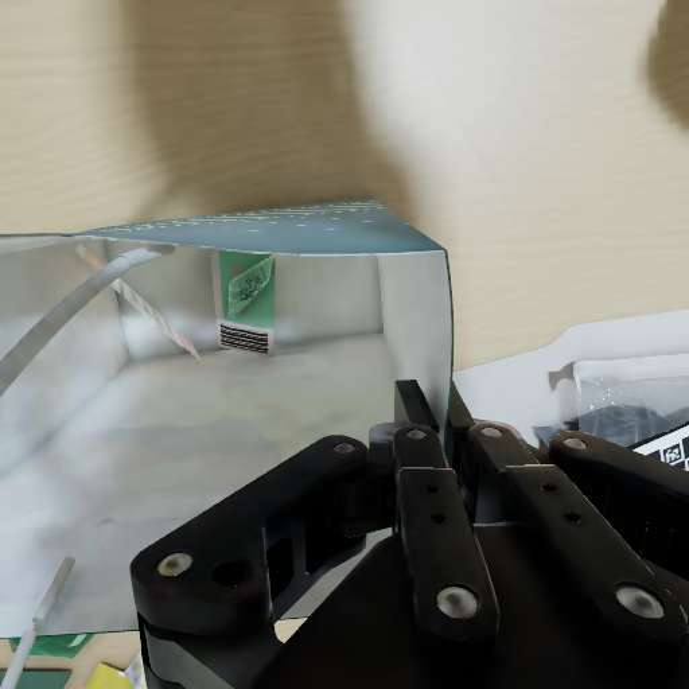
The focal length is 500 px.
Operator: To aim at the small green packet seen at (252, 283), must I shift up or down in what my camera sees?
a: down
b: up
Robot: b
Operator: From this vantage point, how far off is the spot at (217, 264)?
a: 49cm
b: 34cm
Robot: b
Operator: Along the tool's pointing axis, how far past the tip is the small green packet seen at (252, 283)?
a: 15cm
b: 8cm
Robot: a
Operator: For the white packet seen at (148, 314), what's the left/right correction for the gripper?
a: right 16cm
b: left 16cm
Robot: b
Operator: What 3D move, in the hand's own frame, puts the fingertips on the spot at (140, 491)?
a: left 12cm; down 6cm; forward 4cm
b: right 12cm; up 6cm; forward 4cm
c: right 12cm; down 6cm; forward 4cm
d: left 12cm; up 6cm; forward 4cm
Robot: a
Operator: Suppose you drive the end effector forward by 10cm. Would you still come up short of the white packet seen at (148, 314)?
a: Yes
b: No
Robot: a
